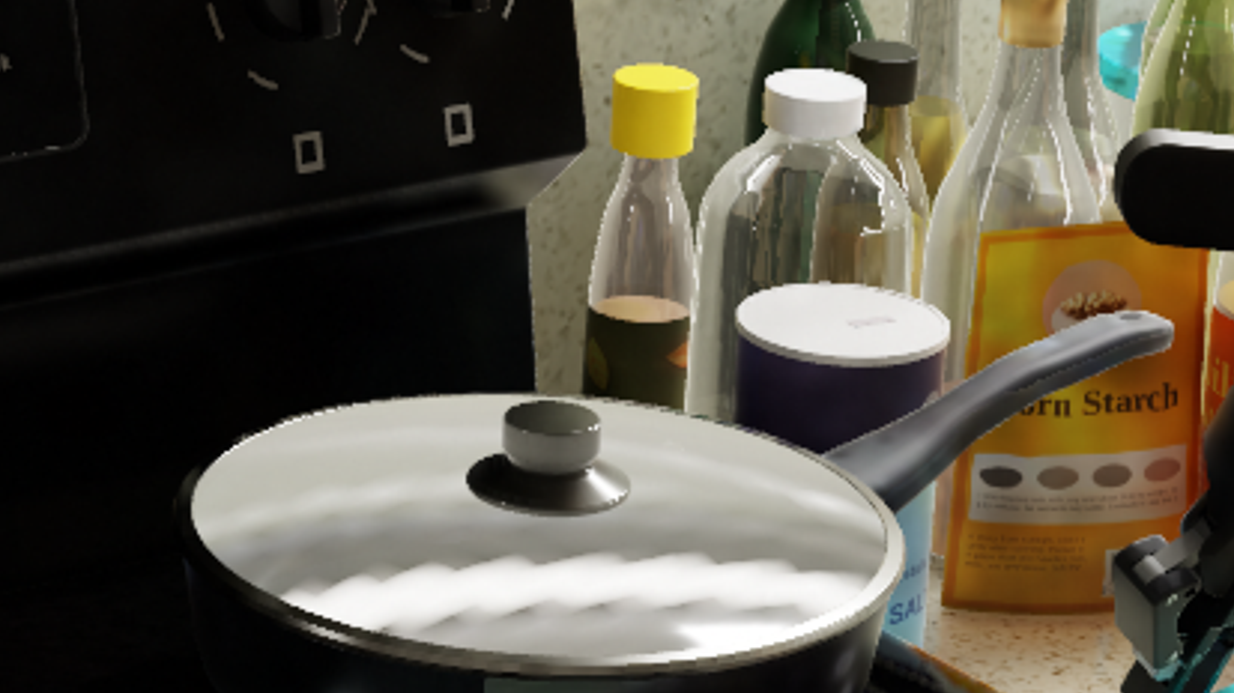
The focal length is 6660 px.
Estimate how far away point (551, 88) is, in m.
2.70
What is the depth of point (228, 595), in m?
2.41
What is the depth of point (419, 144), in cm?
266.4
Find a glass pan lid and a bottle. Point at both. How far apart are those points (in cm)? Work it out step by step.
Glass pan lid: pixel (360, 524), depth ≈ 244.6 cm
Bottle: pixel (1223, 61), depth ≈ 284.4 cm
Offset in the image plane ≈ 39.8 cm
Depth offset = 284.4 - 244.6 = 39.8 cm
Straight-line distance = sqrt(offset in the image plane^2 + depth offset^2) = sqrt(39.8^2 + 39.8^2) = 56.3 cm
